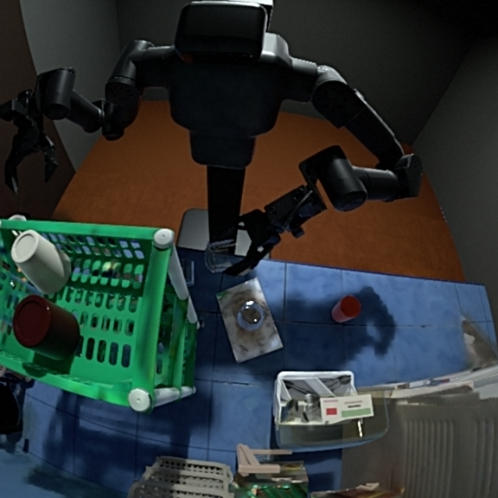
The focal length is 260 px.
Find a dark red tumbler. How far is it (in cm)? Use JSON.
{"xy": [43, 322], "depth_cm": 20.9}
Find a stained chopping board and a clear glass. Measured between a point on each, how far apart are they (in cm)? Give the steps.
Stained chopping board: at (241, 338), depth ~ 70.8 cm
Clear glass: at (217, 260), depth ~ 57.4 cm
Gap across the image ~ 23.5 cm
Depth gap = 70.8 - 57.4 = 13.4 cm
Distance = sqrt(gap across the image**2 + depth gap**2) = sqrt(23.5**2 + 13.4**2) = 27.1 cm
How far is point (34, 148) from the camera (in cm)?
41.1
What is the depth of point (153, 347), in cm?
23.8
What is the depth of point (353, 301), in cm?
75.4
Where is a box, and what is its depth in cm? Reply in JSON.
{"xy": [341, 417], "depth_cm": 39.5}
